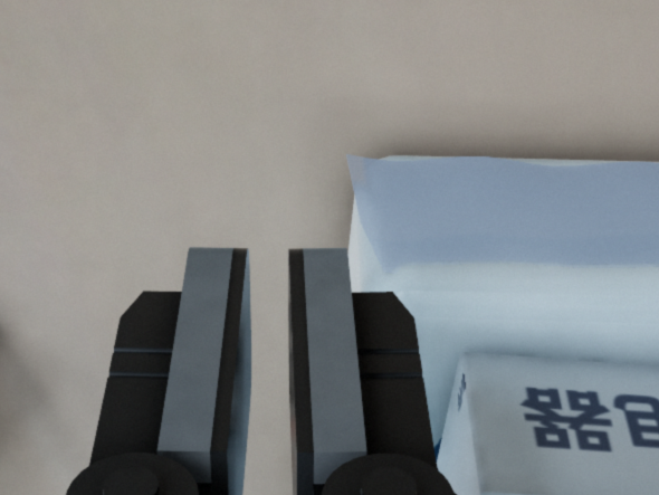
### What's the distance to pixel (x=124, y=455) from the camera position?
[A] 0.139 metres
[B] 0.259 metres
A

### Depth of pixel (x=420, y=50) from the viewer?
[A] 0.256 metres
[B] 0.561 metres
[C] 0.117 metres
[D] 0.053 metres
A

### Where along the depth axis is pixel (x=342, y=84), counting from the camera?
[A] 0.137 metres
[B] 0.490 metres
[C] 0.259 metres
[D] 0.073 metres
C

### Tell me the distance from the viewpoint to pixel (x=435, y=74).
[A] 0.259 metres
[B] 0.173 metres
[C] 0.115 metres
A

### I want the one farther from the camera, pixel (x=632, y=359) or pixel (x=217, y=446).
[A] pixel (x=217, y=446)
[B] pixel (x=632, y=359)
B

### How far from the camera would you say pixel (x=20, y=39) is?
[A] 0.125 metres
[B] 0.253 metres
B

